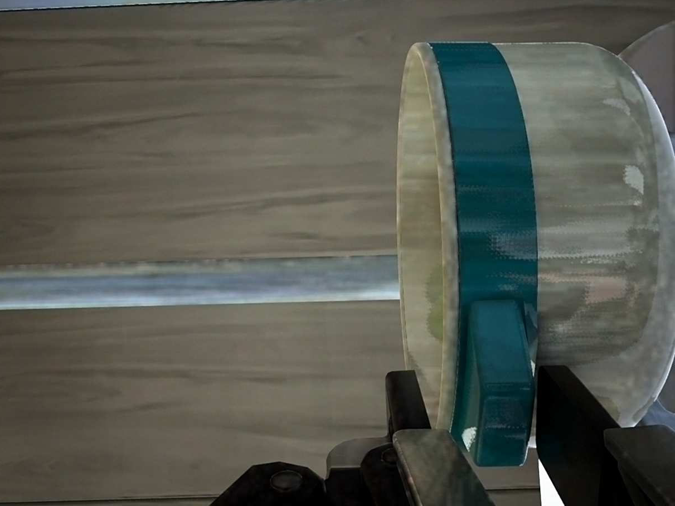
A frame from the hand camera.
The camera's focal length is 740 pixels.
- how far left or right do the fingers have to go to be in line with the spot at (626,83)
[centimeters] Round it.
- 4 cm right
- Distance from the jaw tips to the spot at (409,352) along the approach axis? [centimeters] Round it.
- Roughly 11 cm
- Estimate the distance between the camera and the spot at (589,166). [centimeters] Round it.
- Roughly 17 cm
- Would the gripper have to move left or right to meet the spot at (589,166)?
- Right
- how much further does the gripper need to advance to be level with the spot at (626,83)
[centimeters] Round it.
- Roughly 4 cm
